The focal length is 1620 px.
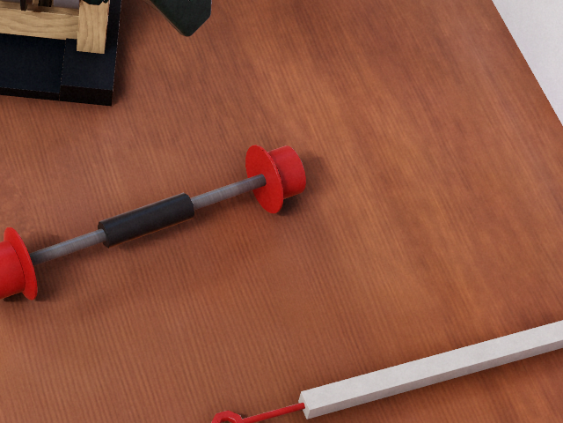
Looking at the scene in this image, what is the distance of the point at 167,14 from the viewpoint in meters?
0.568

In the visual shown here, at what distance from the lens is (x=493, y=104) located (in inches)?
33.46

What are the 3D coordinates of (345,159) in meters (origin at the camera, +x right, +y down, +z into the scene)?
(0.032, -0.026, 0.811)

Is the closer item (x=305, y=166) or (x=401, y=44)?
(x=305, y=166)

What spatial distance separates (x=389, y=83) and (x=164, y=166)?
13.5 cm

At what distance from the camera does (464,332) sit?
75.4 cm

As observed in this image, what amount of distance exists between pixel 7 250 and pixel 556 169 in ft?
0.948

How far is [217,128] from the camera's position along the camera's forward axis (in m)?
0.811

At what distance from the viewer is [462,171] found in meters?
0.817

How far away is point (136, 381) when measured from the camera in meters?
0.711

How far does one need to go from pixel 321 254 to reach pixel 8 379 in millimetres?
162

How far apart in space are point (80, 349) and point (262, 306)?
0.087 m

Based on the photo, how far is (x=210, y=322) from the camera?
73.6cm

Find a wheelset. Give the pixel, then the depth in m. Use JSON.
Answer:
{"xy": [0, 278], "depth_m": 0.703}

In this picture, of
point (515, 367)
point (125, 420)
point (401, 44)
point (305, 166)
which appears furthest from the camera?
point (401, 44)

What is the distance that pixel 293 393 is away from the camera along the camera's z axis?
2.358 ft

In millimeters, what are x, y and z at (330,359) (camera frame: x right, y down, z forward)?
(22, 67, 733)

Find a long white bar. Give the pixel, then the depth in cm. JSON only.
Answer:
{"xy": [559, 332], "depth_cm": 75.1}

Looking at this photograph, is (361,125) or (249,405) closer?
(249,405)
